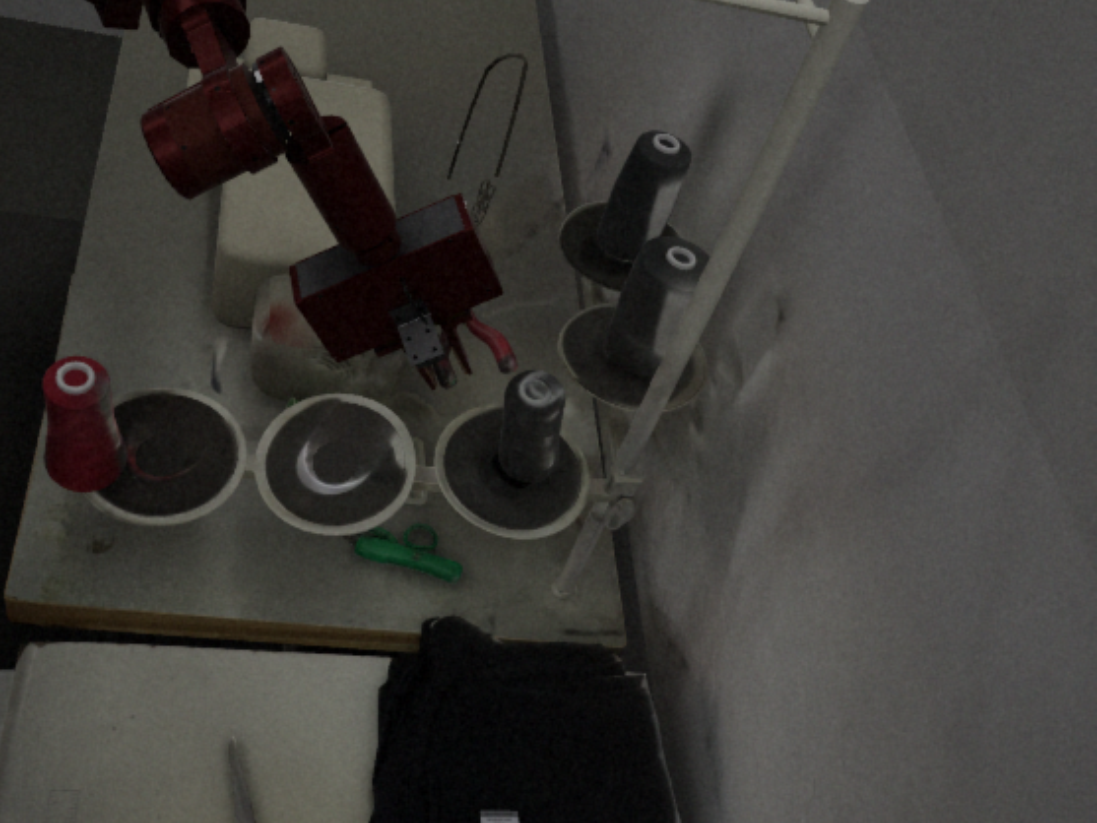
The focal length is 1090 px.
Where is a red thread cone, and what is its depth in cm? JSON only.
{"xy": [95, 453], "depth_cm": 74.0}
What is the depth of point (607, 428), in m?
0.885
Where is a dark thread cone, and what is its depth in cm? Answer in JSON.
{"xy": [639, 186], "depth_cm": 91.9}
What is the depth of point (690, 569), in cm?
98.8
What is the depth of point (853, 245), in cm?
78.8
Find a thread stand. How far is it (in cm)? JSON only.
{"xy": [306, 455], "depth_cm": 83.2}
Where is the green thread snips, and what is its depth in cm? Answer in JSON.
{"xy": [426, 562], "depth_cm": 97.1}
